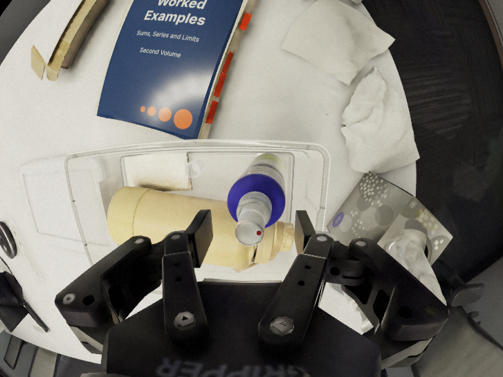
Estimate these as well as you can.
To be aimed dead at the crumpled white tissue at <371, 137>, I should move in my camera view up.
Between the tissue at <313, 38> and the blue spray bottle at <271, 171>, the closer to the fingers is the blue spray bottle.
Relative to the gripper, the crumpled white tissue at <371, 137> is on the right.
Looking down the gripper's axis, the fingertips are behind the crumpled white tissue at <371, 137> by 14.4 centimeters.
Lining up the fingers on the spot at <131, 39> means moving them 17.9 centimeters left and 20.4 centimeters up.
The distance from the fingertips to the spot at <138, 0> is 35.2 centimeters.
The planar move that aligns the end effector with the spot at <191, 99> is 8.4 centimeters left and 10.0 centimeters up.
